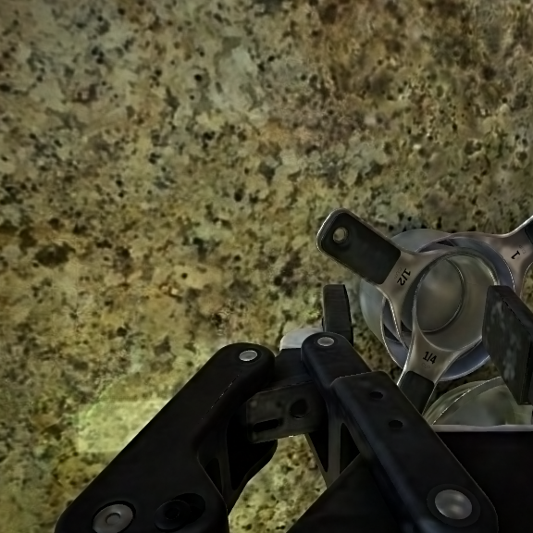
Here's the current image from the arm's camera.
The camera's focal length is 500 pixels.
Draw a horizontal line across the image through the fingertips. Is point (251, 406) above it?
No.
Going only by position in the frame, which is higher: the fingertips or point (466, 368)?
The fingertips.
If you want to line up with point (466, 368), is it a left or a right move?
Right.
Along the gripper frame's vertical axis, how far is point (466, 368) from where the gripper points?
Down: 90 millimeters.
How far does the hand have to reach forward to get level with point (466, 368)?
About 104 millimeters.
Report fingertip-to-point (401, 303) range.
About 105 millimeters.
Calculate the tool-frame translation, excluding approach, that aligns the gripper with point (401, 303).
Right: 12 millimeters / down: 42 millimeters.
